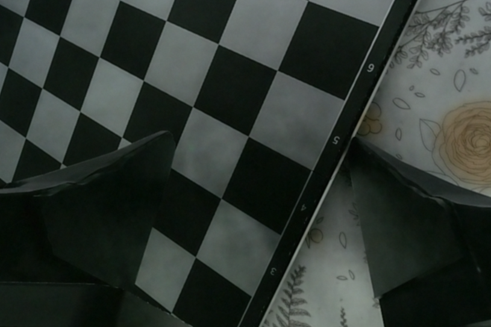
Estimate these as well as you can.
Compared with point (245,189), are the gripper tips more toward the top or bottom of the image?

top

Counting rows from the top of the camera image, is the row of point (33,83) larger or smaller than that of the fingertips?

smaller

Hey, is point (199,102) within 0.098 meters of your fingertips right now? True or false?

true

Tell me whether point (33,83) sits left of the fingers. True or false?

true

